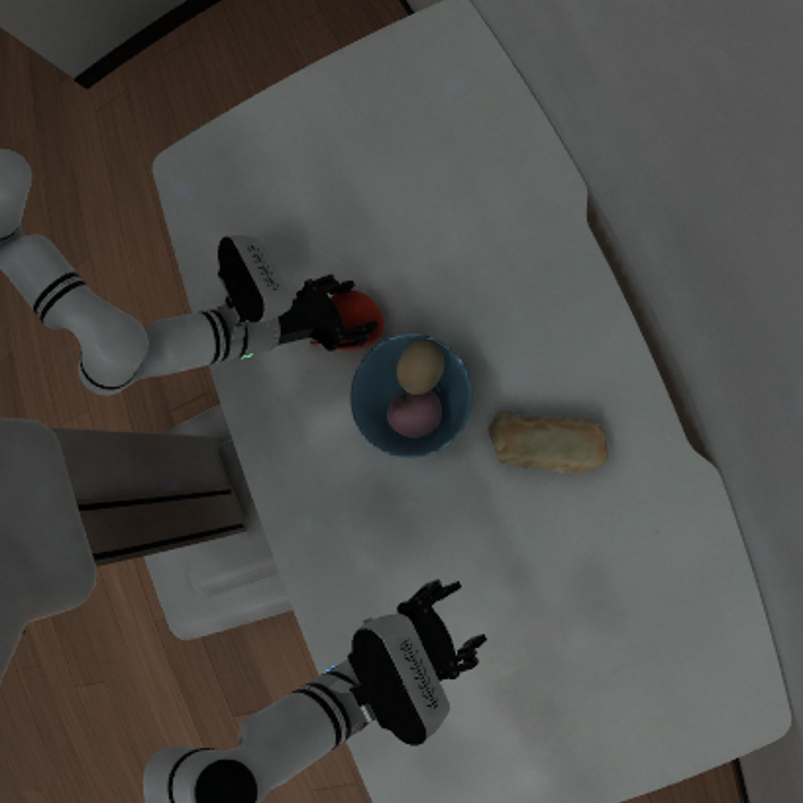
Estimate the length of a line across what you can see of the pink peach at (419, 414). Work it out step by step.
Real size ≈ 6.7 cm
Edge pixels: (387, 414), (441, 414)
Apparent size = 441 - 387 = 54 px
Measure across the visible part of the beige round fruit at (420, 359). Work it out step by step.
Real size ≈ 6.3 cm
Edge pixels: (420, 341), (420, 394)
Apparent size = 394 - 341 = 53 px
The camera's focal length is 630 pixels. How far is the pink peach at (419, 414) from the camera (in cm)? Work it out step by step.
Distance = focal length * real size / apparent size = 630 * 6.7 / 54 = 78.2 cm
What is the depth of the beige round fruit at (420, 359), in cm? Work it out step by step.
Distance = focal length * real size / apparent size = 630 * 6.3 / 53 = 74.9 cm
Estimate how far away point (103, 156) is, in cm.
200.0
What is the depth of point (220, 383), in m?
0.908
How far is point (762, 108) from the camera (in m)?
0.272
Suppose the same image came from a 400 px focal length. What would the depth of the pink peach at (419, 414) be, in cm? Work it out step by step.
Distance = focal length * real size / apparent size = 400 * 6.7 / 54 = 49.6 cm
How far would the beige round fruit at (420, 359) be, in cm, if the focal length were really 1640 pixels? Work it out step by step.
Distance = focal length * real size / apparent size = 1640 * 6.3 / 53 = 194.9 cm
